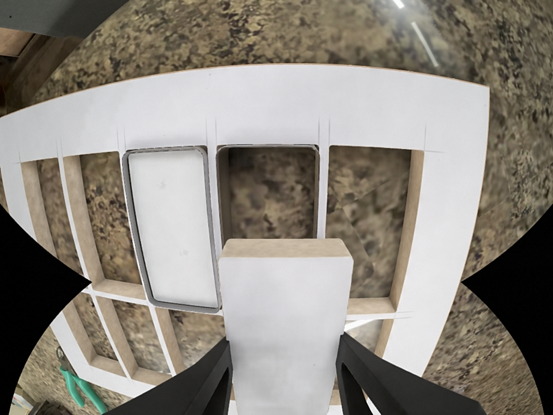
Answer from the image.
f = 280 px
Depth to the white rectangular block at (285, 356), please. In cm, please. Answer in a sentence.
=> Measured from the camera, the white rectangular block at (285, 356) is 11.0 centimetres away.
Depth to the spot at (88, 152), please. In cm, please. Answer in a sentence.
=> Measured from the camera, the spot at (88, 152) is 14.6 centimetres away.
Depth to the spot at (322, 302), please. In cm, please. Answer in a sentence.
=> Measured from the camera, the spot at (322, 302) is 10.3 centimetres away.
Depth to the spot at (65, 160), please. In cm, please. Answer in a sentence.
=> Measured from the camera, the spot at (65, 160) is 15.2 centimetres away.
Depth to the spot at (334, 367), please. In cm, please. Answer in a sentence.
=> Measured from the camera, the spot at (334, 367) is 11.3 centimetres away.
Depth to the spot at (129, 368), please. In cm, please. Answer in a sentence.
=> Measured from the camera, the spot at (129, 368) is 21.6 centimetres away.
